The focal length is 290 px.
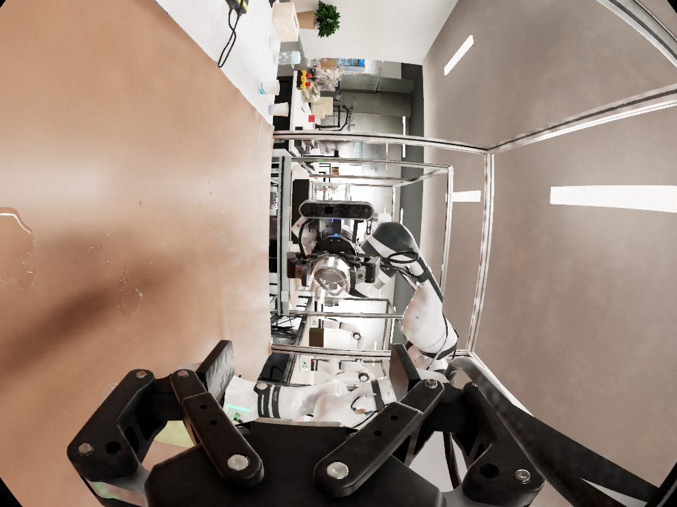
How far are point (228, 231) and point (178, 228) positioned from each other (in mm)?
306

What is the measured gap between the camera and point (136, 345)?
409 millimetres

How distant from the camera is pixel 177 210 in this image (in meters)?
0.556

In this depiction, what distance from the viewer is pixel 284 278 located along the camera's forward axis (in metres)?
2.075

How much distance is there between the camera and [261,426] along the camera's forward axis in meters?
0.080

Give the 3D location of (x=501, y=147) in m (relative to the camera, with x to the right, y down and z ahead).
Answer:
(0.793, -0.511, 1.164)

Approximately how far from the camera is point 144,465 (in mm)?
354

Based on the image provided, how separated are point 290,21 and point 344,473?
156.6 cm

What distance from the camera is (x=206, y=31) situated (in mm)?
529

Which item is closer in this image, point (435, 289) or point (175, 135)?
point (175, 135)

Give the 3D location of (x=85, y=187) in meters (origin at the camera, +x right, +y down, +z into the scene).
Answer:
(-0.356, -0.092, 0.284)

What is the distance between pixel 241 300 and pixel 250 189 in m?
0.438

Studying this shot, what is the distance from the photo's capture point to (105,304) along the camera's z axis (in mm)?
337

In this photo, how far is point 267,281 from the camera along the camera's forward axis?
1429 millimetres

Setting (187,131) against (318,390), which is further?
(318,390)

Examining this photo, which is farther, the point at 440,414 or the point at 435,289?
the point at 435,289

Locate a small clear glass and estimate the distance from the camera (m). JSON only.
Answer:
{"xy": [324, 275], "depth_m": 0.288}

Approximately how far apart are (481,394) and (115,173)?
515mm
